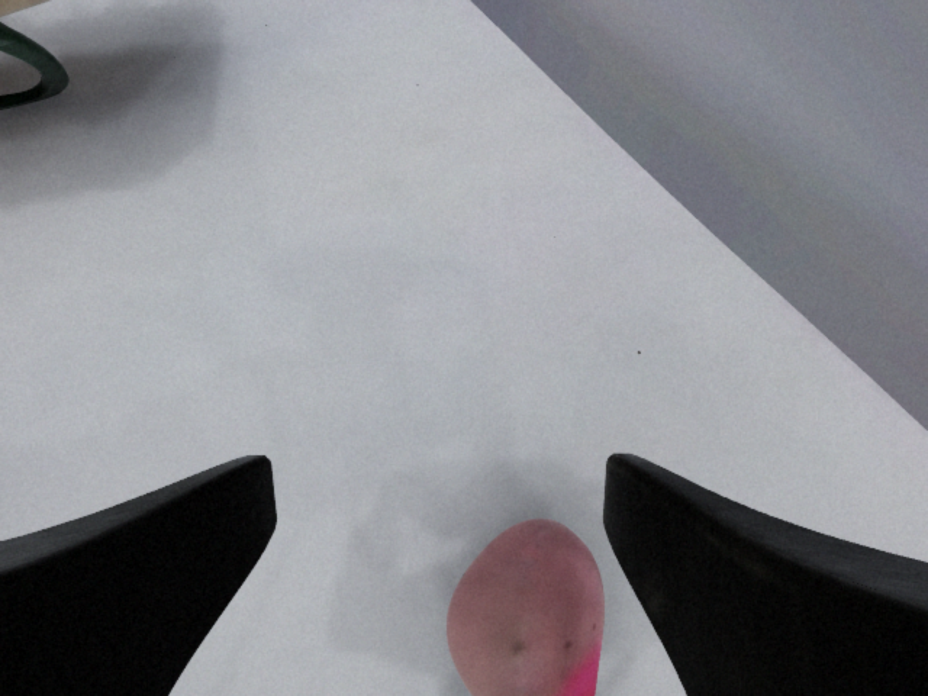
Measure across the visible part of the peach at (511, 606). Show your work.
Actual size: about 5.6 cm
Endpoints: (448, 606), (604, 606)
Apparent size = 604 - 448 = 156 px
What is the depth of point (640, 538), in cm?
7.9
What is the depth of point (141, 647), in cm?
5.9
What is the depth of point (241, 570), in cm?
8.4
